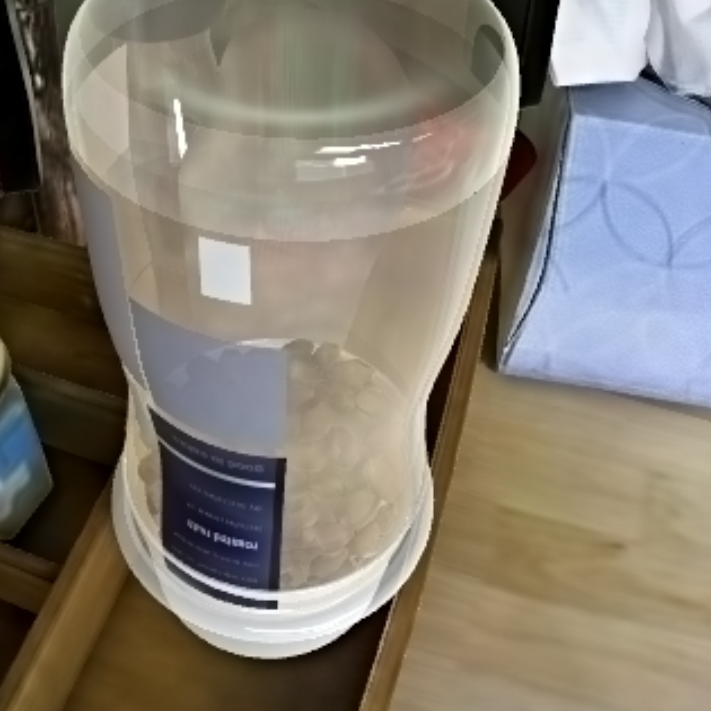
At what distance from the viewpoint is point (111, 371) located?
33.7cm

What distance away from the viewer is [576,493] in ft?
1.085

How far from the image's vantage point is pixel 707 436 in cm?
35.2

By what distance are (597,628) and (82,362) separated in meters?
0.223

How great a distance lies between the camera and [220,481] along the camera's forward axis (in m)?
0.184

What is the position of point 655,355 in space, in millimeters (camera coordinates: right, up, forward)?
(122, -2, 341)

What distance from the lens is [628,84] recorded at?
277 millimetres

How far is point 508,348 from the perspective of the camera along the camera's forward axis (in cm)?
35.1

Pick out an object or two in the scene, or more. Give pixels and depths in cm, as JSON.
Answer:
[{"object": "tall clear plastic jar", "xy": [260, 405], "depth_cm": 15.4}]

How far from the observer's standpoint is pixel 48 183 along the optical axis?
1.120 ft

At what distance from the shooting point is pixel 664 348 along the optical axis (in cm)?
33.7

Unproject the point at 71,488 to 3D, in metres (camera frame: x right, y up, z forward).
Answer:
(-0.102, -0.050, 0.301)
